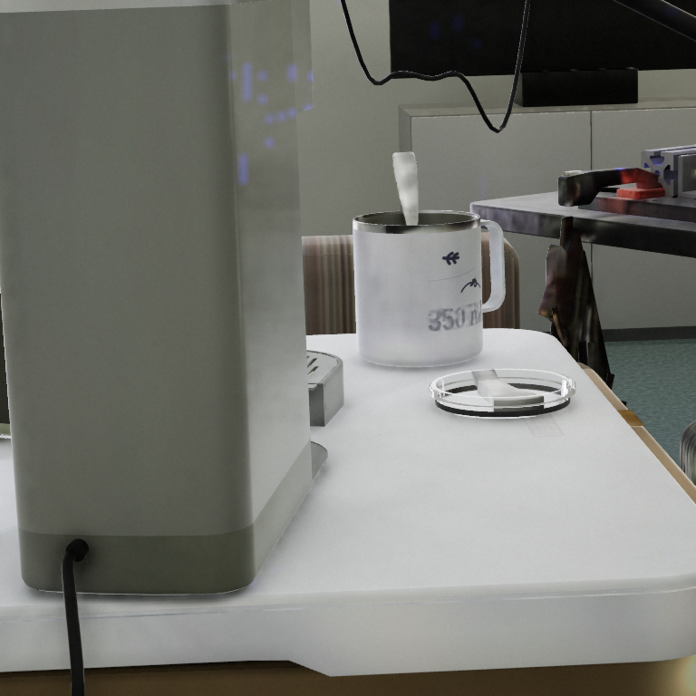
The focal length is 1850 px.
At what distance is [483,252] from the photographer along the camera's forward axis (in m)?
2.115

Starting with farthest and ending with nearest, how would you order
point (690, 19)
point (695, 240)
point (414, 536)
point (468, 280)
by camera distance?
point (690, 19) → point (695, 240) → point (468, 280) → point (414, 536)

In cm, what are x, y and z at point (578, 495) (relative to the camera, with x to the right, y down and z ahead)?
(11.8, 7.5, 94.4)

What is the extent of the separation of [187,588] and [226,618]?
0.022m

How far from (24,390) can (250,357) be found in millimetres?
99

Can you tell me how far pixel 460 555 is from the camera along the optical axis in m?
0.852

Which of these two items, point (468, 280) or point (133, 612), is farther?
point (468, 280)

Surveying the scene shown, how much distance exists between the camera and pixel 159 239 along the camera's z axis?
2.531 ft

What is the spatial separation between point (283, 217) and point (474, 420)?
0.876ft

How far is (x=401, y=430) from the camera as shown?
1091 mm

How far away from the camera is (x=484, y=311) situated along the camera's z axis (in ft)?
4.326

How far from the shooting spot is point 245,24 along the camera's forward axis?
801mm

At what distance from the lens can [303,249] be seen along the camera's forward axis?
6.944 feet

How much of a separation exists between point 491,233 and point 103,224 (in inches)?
23.26

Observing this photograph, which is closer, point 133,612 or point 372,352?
point 133,612

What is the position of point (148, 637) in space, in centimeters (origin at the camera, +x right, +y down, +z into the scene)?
(-8.7, 12.6, 80.5)

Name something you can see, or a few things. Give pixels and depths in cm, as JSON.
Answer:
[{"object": "white mug", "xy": [409, 286], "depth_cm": 124.7}, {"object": "black power cord", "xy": [73, 658], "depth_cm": 75.5}]

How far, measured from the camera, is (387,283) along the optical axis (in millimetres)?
1251
